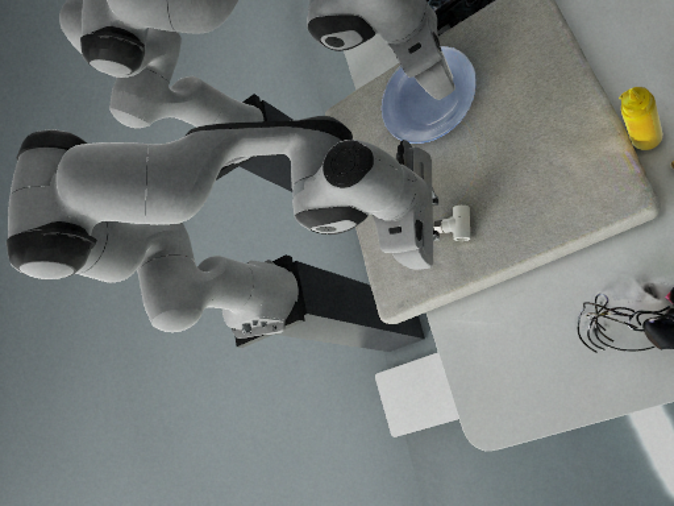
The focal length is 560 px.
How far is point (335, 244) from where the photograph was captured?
2152 millimetres

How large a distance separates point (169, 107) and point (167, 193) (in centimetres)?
65.8

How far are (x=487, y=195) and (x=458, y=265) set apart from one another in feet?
0.446

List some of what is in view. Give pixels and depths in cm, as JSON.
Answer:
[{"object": "yellow squeeze bottle", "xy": [648, 123], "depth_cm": 84.4}, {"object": "white tee pipe", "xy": [464, 235], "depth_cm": 99.8}, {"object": "tangled black electronics", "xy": [665, 328], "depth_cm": 83.8}]

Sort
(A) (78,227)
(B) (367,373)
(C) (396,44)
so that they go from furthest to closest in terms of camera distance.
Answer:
(B) (367,373), (C) (396,44), (A) (78,227)

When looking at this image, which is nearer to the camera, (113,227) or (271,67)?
(113,227)

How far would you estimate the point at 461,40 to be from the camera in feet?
3.669

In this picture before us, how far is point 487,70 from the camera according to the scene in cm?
107.1

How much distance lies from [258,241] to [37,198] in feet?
5.333

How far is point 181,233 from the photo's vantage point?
1.113 m

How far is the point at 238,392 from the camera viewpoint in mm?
2261

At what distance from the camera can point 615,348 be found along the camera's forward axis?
0.891 metres

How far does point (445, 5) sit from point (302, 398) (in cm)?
144.0

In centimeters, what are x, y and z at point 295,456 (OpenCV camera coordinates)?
(-15.0, 73.7, 204.6)

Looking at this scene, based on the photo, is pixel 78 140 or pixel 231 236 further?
pixel 231 236

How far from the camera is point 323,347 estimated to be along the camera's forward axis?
81.92 inches

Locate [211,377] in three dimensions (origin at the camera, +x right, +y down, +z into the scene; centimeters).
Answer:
(-52.6, 52.1, 236.3)

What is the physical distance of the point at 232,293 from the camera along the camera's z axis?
1.190 m
